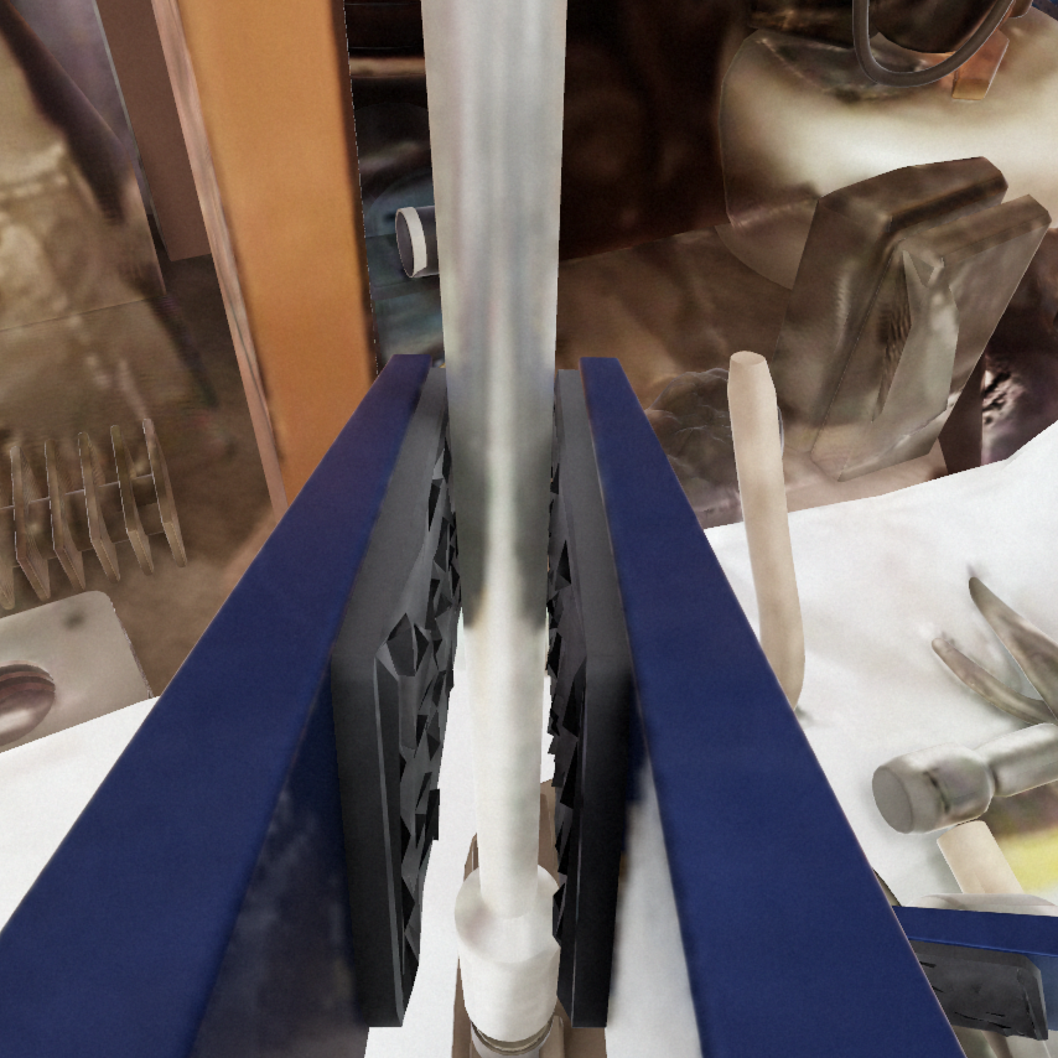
Which has the lower depth value, the hammer or the grey block near (897, 302)?
the hammer
Give me a length estimate for the grey block near (897, 302).
roughly 19.9 centimeters
